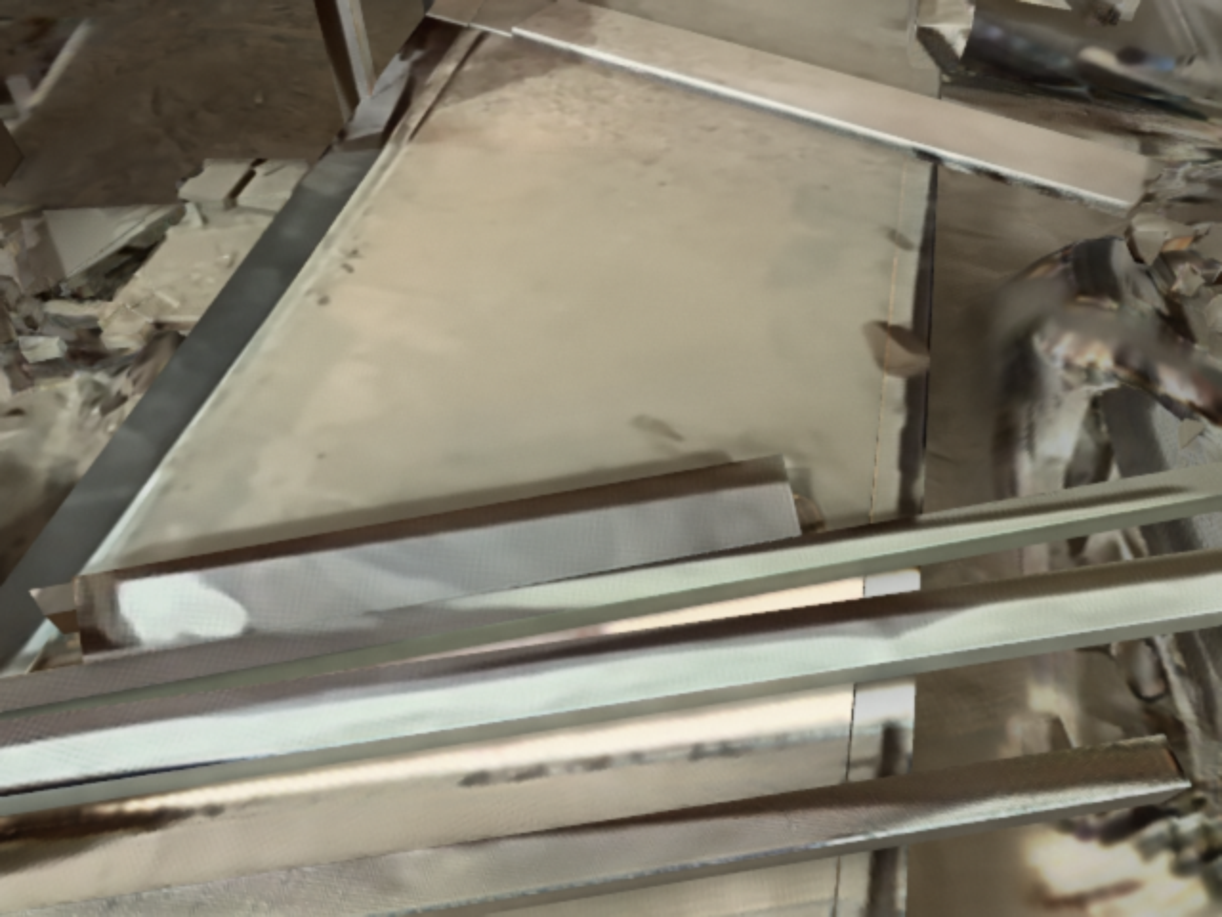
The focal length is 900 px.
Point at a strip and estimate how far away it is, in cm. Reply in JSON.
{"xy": [984, 526], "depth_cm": 64.7}
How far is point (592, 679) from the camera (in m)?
0.560
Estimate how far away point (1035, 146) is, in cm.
96.3
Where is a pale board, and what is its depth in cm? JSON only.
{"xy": [195, 600], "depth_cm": 56.7}
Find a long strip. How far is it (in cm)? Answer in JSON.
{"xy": [1121, 765], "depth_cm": 53.9}
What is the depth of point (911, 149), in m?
0.963
